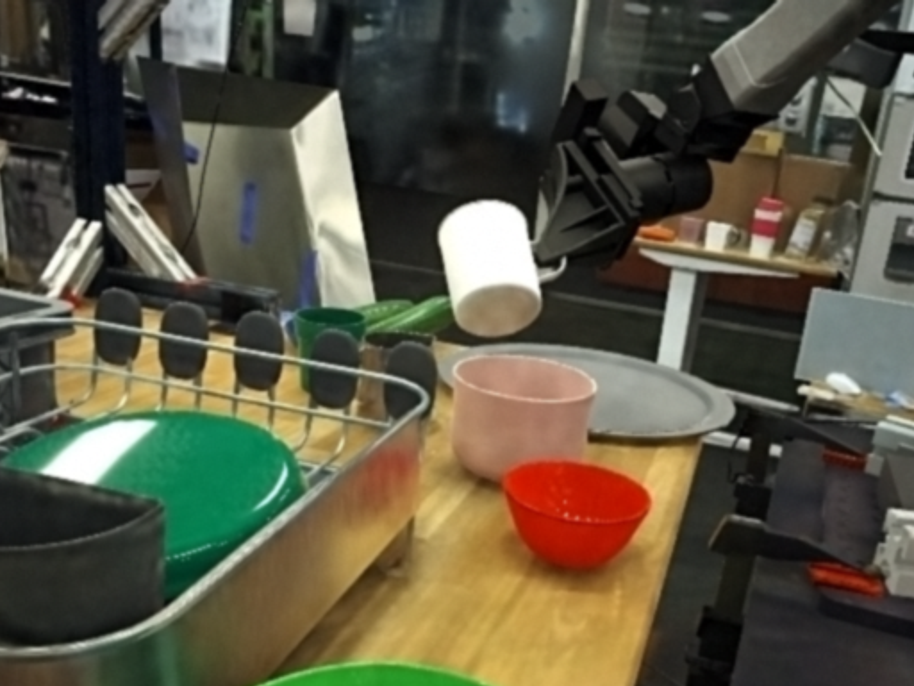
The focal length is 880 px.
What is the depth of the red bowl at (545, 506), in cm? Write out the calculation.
True span ~ 9.5 cm
Edges: (512, 514), (646, 514)
Apparent span = 646 - 512 = 134 px
Distance = focal length * true span / apparent span = 880 * 9.5 / 134 = 62.4 cm
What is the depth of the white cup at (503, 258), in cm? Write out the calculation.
True span ~ 10.2 cm
Edges: (490, 200), (519, 330)
Apparent span = sqrt((519 - 490)**2 + (330 - 200)**2) = 133 px
Distance = focal length * true span / apparent span = 880 * 10.2 / 133 = 67.5 cm
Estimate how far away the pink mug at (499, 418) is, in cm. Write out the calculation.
True span ~ 11.9 cm
Edges: (451, 415), (588, 424)
Apparent span = sqrt((588 - 451)**2 + (424 - 415)**2) = 137 px
Distance = focal length * true span / apparent span = 880 * 11.9 / 137 = 76.4 cm
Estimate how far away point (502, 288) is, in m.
0.645
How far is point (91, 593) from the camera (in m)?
0.304
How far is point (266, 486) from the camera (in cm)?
50.6
